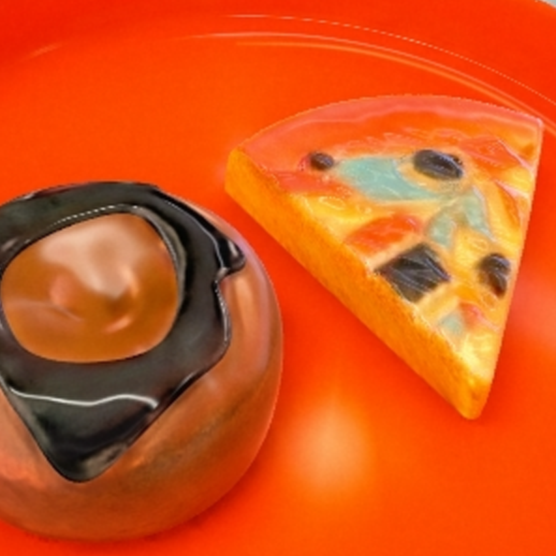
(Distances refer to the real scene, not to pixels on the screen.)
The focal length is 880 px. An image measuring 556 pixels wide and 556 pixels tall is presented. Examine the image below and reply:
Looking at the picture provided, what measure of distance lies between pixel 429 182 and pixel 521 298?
0.029 metres

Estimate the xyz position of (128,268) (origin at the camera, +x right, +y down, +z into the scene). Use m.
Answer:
(-0.023, -0.001, 0.135)

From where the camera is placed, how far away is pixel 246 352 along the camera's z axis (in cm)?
12.6

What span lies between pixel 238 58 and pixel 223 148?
0.034m

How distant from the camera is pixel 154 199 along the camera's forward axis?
0.459 feet

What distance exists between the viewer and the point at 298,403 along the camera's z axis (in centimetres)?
14.8

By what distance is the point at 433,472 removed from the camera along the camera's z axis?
14.1cm

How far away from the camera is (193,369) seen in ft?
0.393

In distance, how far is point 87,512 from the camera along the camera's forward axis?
0.119 meters

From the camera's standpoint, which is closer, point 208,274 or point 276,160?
point 208,274

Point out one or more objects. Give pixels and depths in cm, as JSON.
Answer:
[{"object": "brown donut toy", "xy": [47, 343], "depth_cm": 12.5}, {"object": "toy pizza slice", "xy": [349, 193], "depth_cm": 16.0}]

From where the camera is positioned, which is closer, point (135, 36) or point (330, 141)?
point (330, 141)

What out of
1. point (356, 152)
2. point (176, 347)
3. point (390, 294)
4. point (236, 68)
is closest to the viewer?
point (176, 347)

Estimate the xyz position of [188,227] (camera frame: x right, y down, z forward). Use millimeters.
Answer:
(-14, -8, 136)

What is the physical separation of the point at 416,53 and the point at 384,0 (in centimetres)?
1.5

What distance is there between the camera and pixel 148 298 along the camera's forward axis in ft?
0.431

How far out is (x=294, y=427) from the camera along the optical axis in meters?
0.145

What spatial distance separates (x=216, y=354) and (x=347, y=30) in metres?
0.127
